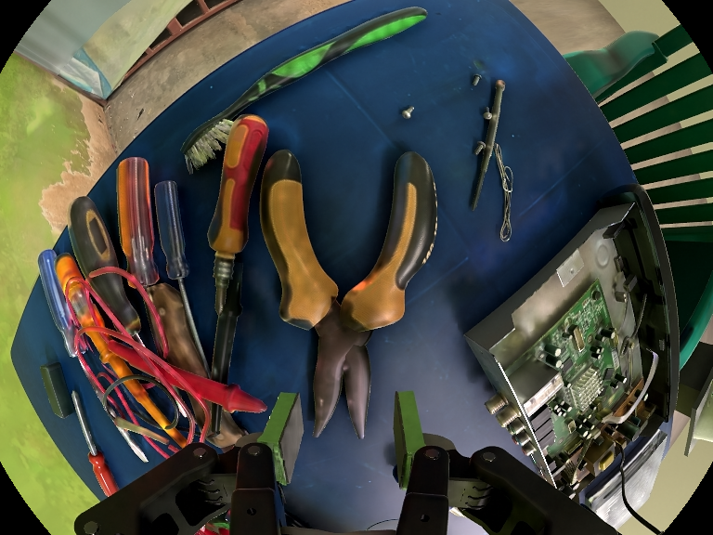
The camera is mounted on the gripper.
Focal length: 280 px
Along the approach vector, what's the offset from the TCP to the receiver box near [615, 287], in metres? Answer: Close to 0.035 m.
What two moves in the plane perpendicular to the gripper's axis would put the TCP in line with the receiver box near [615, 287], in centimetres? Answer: The alignment correction needed for the receiver box near [615, 287] in the gripper's own frame is 20.9 cm to the right and 5.2 cm up.
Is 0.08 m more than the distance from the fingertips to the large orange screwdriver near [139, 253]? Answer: no
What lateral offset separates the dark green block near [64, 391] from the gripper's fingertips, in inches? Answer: Roughly 11.1 in to the left for the dark green block near [64, 391].
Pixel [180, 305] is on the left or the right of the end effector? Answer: The answer is left.
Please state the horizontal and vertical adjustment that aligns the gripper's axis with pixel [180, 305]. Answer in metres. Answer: The alignment correction needed for pixel [180, 305] in gripper coordinates is 0.098 m to the left and 0.047 m up.
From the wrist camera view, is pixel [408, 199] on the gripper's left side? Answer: no
